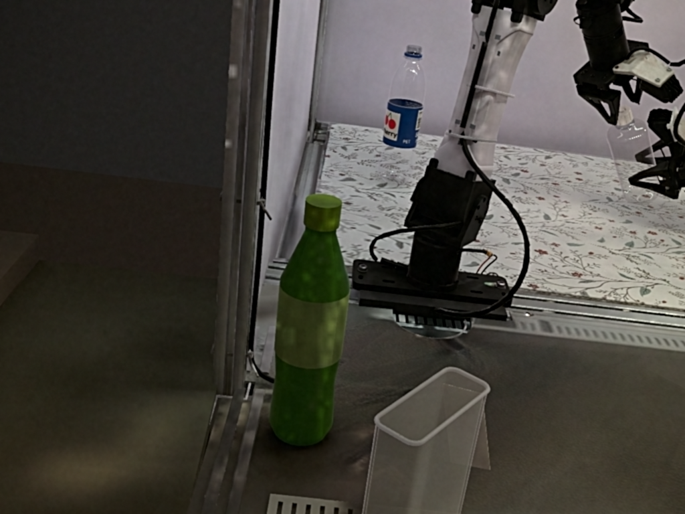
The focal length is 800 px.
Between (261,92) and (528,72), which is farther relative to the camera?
(528,72)

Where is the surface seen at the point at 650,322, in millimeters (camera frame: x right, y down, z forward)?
(399, 85, 1043)

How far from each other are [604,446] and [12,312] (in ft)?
2.063

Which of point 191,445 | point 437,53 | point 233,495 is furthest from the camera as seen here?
point 437,53

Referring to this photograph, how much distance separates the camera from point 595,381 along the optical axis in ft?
2.906

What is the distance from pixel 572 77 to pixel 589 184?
28.0 centimetres

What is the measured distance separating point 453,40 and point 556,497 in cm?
116.8

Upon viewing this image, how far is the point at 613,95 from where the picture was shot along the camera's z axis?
119.1 cm

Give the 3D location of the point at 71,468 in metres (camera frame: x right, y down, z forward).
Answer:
(-0.222, 0.173, 0.661)

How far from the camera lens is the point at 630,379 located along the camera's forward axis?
2.941 feet

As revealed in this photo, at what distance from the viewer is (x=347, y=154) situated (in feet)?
5.018

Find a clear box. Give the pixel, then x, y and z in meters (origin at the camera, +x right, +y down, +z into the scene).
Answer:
[443,409], at (0.067, 0.101, 0.535)

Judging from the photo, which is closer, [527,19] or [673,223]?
[527,19]

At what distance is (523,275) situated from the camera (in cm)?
88.5

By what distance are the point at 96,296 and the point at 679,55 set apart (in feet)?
4.323

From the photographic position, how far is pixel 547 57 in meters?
1.678

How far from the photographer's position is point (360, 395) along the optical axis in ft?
2.663

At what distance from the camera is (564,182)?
153.8cm

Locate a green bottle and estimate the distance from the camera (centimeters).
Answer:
(323, 287), 65.8 centimeters
